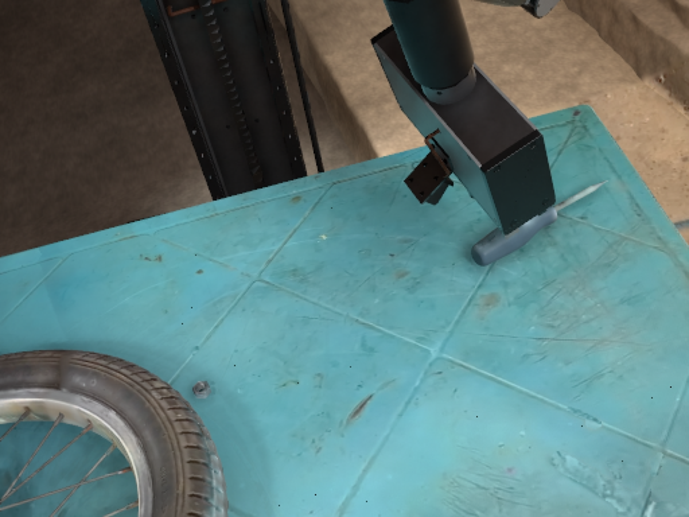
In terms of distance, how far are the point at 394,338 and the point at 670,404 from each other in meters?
0.220

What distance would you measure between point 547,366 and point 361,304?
0.167m

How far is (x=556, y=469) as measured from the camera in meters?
0.589

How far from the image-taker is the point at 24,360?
2.169 ft

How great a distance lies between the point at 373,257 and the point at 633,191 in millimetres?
249

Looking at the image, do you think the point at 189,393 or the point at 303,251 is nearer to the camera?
the point at 189,393

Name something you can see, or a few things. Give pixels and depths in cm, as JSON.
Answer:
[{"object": "wheel", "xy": [38, 383], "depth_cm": 64.6}, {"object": "blue handled screwdriver", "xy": [502, 247], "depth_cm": 70.8}]

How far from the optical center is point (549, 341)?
661 millimetres

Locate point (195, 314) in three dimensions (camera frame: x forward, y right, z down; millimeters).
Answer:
(732, -134, 50)

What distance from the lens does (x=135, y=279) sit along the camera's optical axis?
2.528 feet

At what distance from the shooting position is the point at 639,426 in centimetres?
60.1

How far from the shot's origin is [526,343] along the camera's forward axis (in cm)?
66.2

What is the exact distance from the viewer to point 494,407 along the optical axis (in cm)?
62.8

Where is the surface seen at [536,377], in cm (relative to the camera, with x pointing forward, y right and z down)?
(64.0, 15.1, 9.4)

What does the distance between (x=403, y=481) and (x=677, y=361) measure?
0.234 meters

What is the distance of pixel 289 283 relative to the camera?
2.428ft

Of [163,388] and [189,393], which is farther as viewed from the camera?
[189,393]
